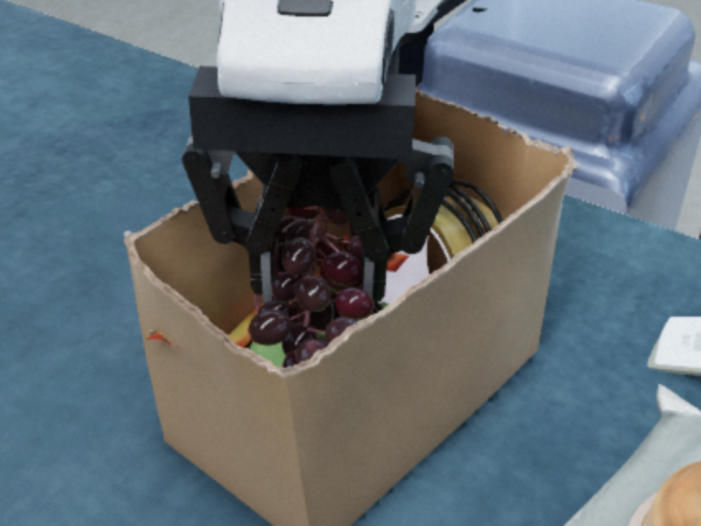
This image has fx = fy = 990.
[request] Distance between the surface at x=37, y=406 and the brown cardboard box near x=221, y=393 please
Reply in plain English.
[reply] Close to 18.9 centimetres.
[request] Distance of the surface at x=320, y=352 relative to the surface at x=437, y=32? Reply in plain English.
[reply] I'd say 62.0 centimetres.
[request] Distance of the brown cardboard box near x=221, y=393 from camera < 80 centimetres? Return a boolean.
[reply] True
